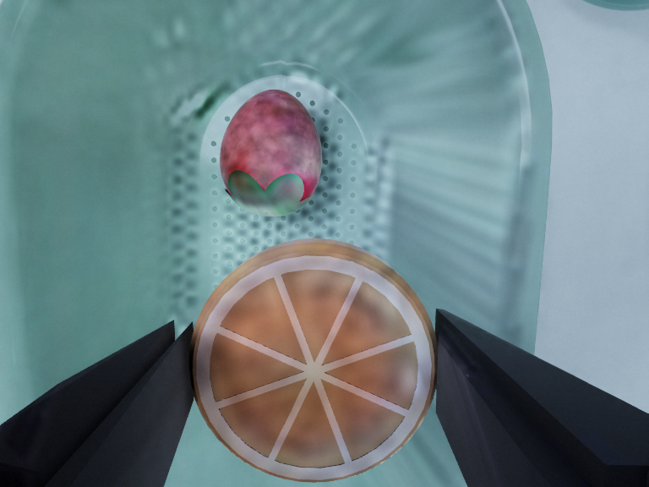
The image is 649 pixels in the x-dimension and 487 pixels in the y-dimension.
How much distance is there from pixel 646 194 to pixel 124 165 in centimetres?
27.3

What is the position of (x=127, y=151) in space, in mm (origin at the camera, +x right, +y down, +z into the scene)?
(-89, -41, 181)

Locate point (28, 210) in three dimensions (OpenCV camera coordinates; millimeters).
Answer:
(-102, -11, 139)

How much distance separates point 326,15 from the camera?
0.176 meters

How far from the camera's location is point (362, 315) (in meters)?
0.086

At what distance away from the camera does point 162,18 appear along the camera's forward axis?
162mm

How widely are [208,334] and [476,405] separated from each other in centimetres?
5.4

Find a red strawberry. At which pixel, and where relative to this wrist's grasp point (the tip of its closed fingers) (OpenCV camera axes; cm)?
[273,177], offset (-2.0, -5.4, 6.8)

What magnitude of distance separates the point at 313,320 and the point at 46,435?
0.168 ft

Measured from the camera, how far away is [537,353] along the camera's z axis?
0.773 ft

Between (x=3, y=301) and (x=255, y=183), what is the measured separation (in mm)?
98

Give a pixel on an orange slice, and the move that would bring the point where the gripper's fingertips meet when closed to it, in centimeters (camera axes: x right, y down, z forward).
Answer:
[275,369], offset (-0.8, 0.2, -1.6)

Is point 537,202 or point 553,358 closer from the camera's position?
point 537,202

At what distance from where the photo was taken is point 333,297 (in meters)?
0.086

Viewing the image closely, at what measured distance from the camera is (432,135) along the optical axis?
171 millimetres

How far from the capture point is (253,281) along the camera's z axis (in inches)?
3.34

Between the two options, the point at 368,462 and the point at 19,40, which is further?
the point at 19,40

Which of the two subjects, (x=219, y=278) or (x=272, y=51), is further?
(x=219, y=278)

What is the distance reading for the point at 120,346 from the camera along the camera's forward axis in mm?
182
